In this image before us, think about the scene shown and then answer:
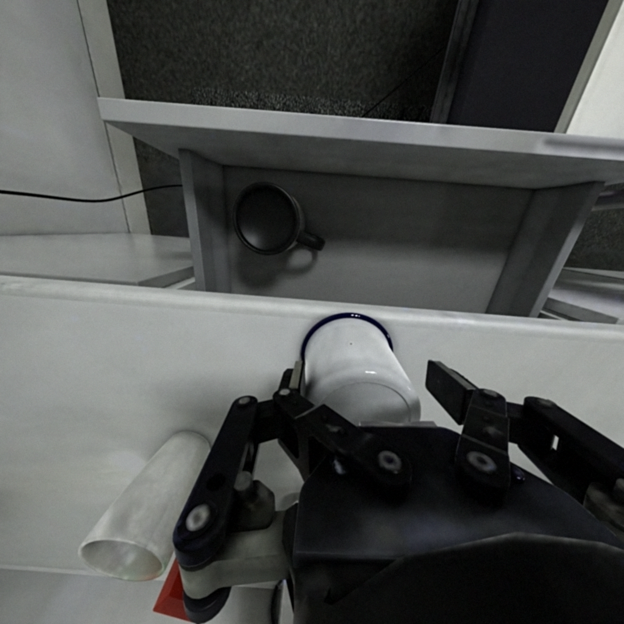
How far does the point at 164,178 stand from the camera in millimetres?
946

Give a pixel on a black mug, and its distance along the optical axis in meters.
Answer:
[280,225], 0.278 meters

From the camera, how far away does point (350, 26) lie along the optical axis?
757 millimetres

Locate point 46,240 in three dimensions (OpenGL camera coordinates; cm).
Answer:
(-67.9, 18.4, -54.0)

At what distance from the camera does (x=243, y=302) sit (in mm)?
203

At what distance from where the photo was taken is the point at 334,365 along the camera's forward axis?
0.137 meters

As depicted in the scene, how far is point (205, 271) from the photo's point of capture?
0.328 m

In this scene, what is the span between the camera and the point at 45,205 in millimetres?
635

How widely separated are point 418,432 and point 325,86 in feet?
3.870

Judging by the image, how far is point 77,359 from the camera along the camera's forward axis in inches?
8.94

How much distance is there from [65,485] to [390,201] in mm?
651

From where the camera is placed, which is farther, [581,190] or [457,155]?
[581,190]

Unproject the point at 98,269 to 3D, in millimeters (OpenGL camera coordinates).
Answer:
(-308, 61, -304)

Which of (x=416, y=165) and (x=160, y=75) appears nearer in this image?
(x=416, y=165)

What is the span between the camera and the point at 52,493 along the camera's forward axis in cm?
31.8

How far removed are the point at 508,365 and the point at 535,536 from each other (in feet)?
0.825

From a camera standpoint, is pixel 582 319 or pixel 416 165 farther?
pixel 582 319

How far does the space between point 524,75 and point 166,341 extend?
3.786 ft
